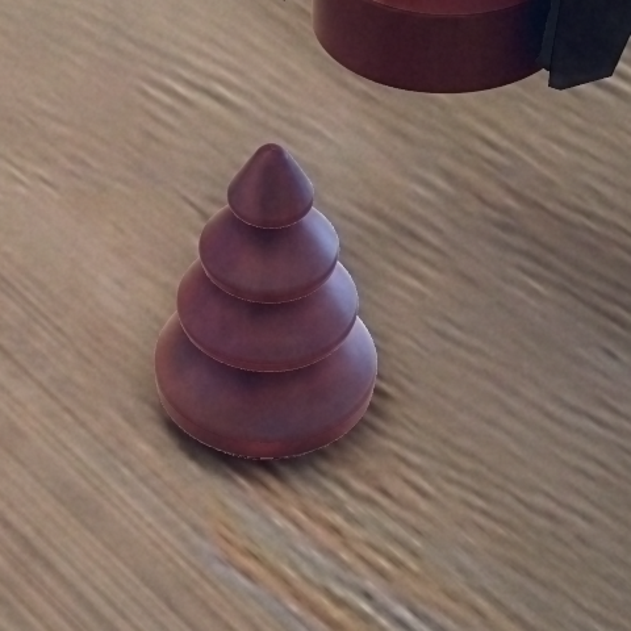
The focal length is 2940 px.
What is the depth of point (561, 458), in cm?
45.2
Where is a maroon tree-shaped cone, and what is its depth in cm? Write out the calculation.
Location: (250, 355)
Endpoints: (214, 213), (295, 456)
Size in pixels = sqrt((295 - 214)**2 + (456 - 213)**2) = 256 px
True size ~ 4.0 cm
Depth = focal length * true size / size in pixels = 2940 * 4.0 / 256 = 45.9 cm
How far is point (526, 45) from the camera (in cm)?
44.4
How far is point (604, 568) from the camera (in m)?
0.436
